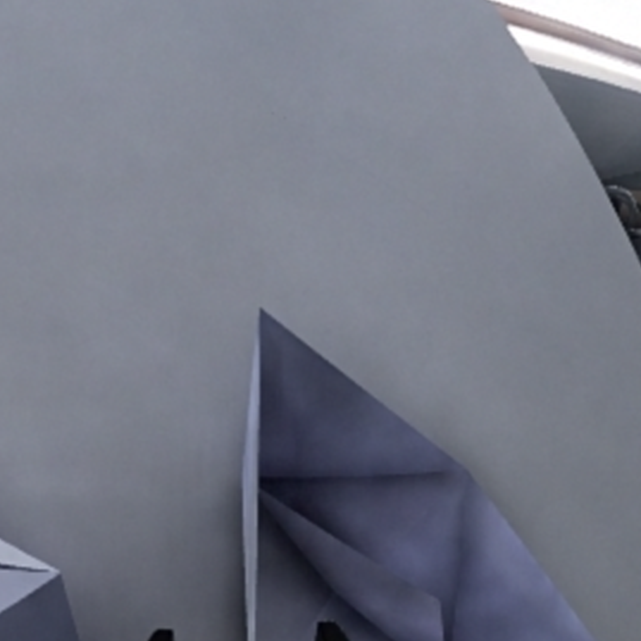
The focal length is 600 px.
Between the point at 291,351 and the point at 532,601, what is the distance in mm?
110

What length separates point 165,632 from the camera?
0.311 feet

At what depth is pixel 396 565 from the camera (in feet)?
0.62

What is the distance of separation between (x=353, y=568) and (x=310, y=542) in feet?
0.06

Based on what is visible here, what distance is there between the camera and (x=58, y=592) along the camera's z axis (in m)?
0.11

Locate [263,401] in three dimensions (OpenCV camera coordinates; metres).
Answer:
(-0.015, 0.022, 0.161)

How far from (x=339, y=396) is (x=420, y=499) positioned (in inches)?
2.32

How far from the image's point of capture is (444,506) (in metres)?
0.20

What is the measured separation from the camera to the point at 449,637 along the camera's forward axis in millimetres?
186

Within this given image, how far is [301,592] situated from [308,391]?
0.217 feet

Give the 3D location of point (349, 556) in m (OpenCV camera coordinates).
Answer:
(0.009, 0.067, 0.162)

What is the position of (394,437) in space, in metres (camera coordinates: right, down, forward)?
(0.023, 0.036, 0.181)

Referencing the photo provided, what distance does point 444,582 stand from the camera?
0.625ft

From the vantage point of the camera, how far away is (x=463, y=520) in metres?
0.20

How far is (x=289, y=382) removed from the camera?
15.7cm

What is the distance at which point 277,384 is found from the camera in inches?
6.17
